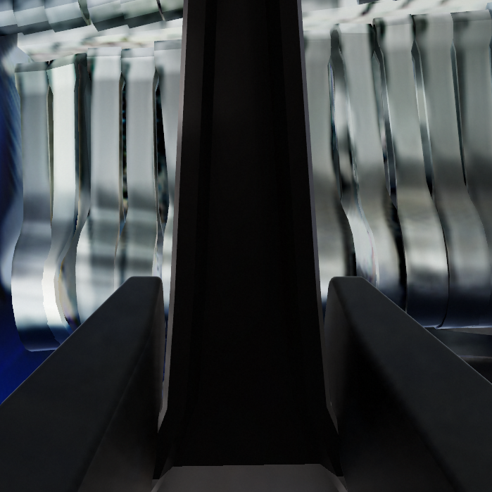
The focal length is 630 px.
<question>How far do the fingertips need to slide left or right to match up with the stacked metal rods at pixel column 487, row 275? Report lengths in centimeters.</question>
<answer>10.6 cm right</answer>
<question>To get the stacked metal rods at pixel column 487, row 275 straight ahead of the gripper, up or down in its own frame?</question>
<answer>down</answer>
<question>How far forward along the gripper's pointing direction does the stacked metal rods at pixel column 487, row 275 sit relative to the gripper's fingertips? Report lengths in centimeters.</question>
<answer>14.0 cm</answer>
